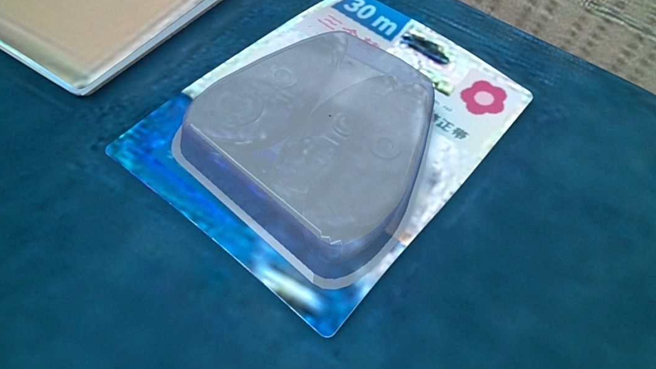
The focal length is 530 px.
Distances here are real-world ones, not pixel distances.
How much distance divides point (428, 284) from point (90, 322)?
0.408 feet

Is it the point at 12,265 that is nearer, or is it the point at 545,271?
the point at 12,265

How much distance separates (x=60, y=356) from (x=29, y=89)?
0.124 meters

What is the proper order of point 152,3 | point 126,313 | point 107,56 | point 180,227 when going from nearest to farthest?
point 126,313 → point 180,227 → point 107,56 → point 152,3

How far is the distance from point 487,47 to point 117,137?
0.667 ft

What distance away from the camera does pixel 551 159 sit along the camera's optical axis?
257 millimetres

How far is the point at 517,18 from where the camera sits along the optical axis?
64.8 centimetres

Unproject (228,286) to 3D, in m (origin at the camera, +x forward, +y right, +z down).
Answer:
(0.200, -0.037, 0.038)

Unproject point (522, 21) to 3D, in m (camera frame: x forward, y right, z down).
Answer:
(0.647, 0.244, -0.205)

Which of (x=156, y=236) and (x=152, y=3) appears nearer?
(x=156, y=236)

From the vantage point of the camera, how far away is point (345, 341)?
194 millimetres

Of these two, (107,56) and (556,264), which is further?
(107,56)

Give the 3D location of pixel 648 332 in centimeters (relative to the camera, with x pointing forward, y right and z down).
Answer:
(21.1, 13.1, 6.0)

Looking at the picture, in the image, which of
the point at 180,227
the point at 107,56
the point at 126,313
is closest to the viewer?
the point at 126,313

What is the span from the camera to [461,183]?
0.238m

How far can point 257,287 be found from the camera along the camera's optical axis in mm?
201

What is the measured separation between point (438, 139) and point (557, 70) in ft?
0.325

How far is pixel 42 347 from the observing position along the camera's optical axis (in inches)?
7.12

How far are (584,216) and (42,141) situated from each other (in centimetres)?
24.1

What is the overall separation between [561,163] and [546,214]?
0.034m

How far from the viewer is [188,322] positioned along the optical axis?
19.1 cm

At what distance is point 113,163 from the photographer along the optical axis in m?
0.224

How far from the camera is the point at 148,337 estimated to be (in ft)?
0.612
